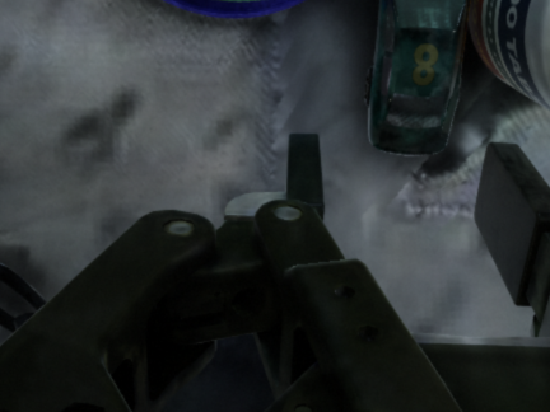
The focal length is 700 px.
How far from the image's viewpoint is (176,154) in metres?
0.22

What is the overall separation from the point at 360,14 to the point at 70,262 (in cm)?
12.5

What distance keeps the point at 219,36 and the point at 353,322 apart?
0.463ft

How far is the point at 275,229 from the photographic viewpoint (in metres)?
0.12

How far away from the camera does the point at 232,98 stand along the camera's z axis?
217 mm

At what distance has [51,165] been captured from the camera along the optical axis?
0.23 metres

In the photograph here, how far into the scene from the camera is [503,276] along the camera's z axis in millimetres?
149

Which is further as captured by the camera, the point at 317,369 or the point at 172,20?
the point at 172,20

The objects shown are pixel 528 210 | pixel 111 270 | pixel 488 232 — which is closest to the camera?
pixel 111 270

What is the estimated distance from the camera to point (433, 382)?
0.263 feet

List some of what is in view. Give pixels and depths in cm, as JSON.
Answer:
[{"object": "toy car", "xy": [415, 76], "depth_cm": 19.3}]

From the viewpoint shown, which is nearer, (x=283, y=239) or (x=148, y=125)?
(x=283, y=239)

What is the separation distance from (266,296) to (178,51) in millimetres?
113

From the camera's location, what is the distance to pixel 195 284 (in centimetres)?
11.7

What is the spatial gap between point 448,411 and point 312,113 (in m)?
0.15

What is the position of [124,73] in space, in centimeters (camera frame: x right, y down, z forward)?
(-4.6, -4.1, 21.6)

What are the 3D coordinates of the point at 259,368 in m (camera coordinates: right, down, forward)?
(-0.004, 0.043, 0.184)

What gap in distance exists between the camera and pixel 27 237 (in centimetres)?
23.6
